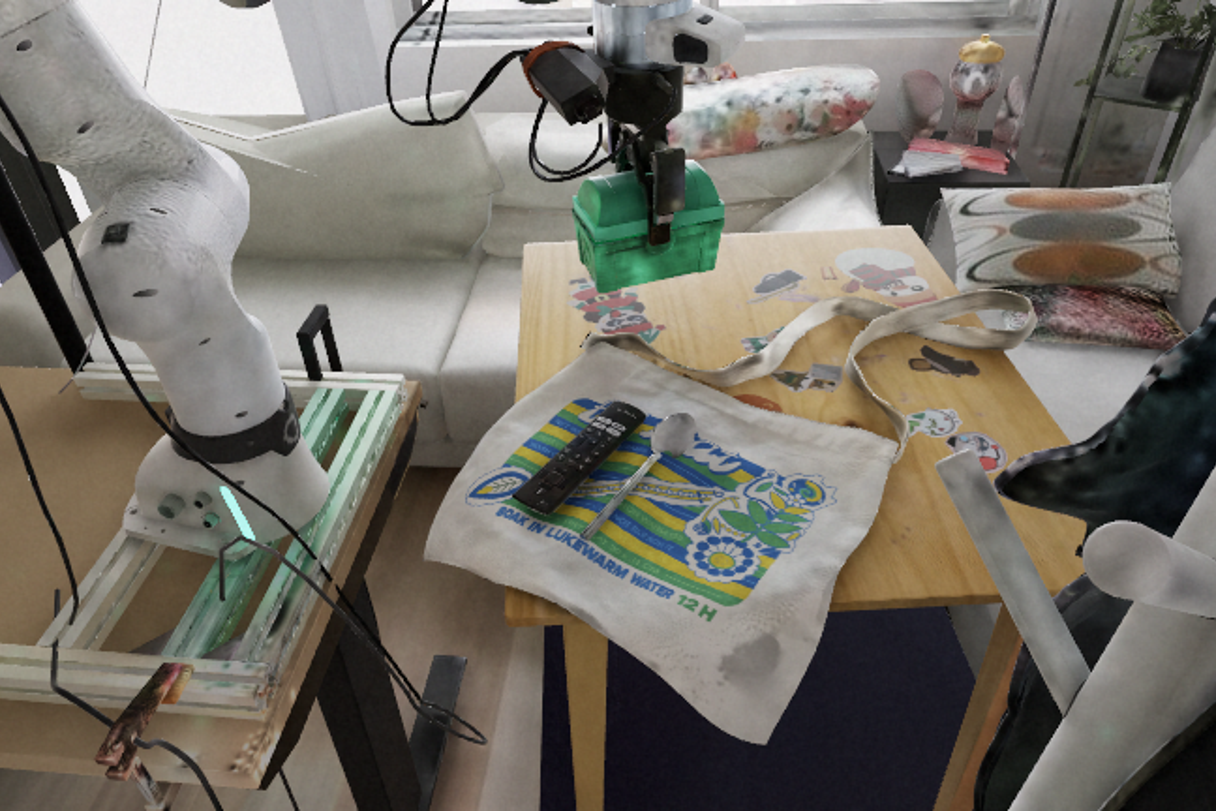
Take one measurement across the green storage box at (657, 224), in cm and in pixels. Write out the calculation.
Real size ≈ 15.3 cm
Edge pixels: (576, 239), (724, 213)
Apparent size = √((724 - 576)² + (239 - 213)²) = 150 px
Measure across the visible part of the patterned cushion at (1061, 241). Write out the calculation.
Real size ≈ 21.7 cm
Edge pixels: (1060, 189), (1062, 285)
Apparent size = √((1062 - 1060)² + (285 - 189)²) = 96 px
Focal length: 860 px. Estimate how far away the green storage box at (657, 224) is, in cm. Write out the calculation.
Depth = focal length × real size / apparent size = 860 × 15.3 / 150 = 87.7 cm
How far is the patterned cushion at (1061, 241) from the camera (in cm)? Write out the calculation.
Depth = focal length × real size / apparent size = 860 × 21.7 / 96 = 194.4 cm
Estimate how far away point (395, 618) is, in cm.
184.1
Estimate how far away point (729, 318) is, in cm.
95.6
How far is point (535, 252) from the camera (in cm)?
109.3
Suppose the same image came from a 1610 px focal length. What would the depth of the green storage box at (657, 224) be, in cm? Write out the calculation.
Depth = focal length × real size / apparent size = 1610 × 15.3 / 150 = 164.2 cm
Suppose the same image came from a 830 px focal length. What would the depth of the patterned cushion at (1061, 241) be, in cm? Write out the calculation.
Depth = focal length × real size / apparent size = 830 × 21.7 / 96 = 187.6 cm
